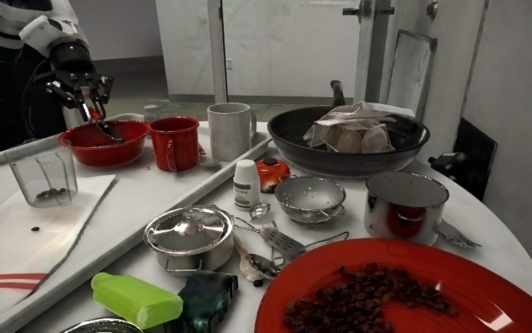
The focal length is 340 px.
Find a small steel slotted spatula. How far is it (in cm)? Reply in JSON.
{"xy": [269, 229], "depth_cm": 44.3}
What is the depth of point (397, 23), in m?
1.753
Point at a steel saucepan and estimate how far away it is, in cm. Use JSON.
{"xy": [404, 208], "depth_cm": 38.0}
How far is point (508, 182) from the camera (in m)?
0.678
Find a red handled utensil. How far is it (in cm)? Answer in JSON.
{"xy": [109, 130], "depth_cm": 61.2}
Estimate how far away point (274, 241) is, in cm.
42.1
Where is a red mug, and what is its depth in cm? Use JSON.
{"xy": [174, 149], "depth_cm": 59.3}
